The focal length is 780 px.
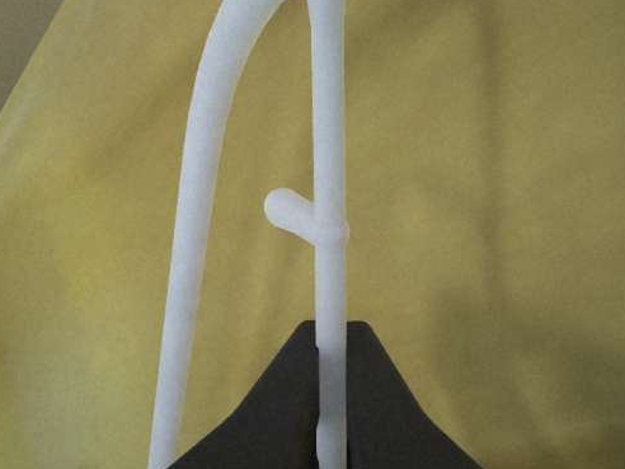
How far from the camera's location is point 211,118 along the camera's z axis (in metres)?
0.129

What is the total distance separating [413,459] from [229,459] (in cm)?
1.7

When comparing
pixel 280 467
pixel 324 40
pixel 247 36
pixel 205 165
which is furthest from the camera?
pixel 205 165

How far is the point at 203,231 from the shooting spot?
0.144 metres

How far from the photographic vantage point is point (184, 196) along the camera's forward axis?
0.140 metres

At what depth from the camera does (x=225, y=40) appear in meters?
0.117

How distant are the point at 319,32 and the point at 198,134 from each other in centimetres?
4.4

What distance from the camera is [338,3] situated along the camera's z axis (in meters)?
0.093

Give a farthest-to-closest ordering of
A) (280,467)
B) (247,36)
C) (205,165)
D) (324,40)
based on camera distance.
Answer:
(205,165)
(247,36)
(324,40)
(280,467)

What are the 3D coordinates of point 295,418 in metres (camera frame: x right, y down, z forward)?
(-0.002, 0.019, 0.081)

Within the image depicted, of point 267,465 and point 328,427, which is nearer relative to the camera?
point 267,465

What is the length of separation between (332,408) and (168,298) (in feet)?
0.198

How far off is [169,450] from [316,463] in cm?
7.9

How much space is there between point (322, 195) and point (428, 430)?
0.108 ft

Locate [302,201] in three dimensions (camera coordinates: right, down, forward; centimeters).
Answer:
(-0.1, -0.4, 10.5)

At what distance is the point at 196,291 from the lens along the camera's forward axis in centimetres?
15.2

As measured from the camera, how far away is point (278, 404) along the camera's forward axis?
0.084 meters

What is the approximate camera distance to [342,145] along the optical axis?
0.316ft

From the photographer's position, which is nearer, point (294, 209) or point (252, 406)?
point (252, 406)

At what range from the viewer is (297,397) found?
0.086 metres

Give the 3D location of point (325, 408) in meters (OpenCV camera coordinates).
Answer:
(0.002, 0.023, 0.103)

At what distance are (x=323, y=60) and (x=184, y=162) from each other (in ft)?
0.162

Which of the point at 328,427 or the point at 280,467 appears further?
the point at 328,427
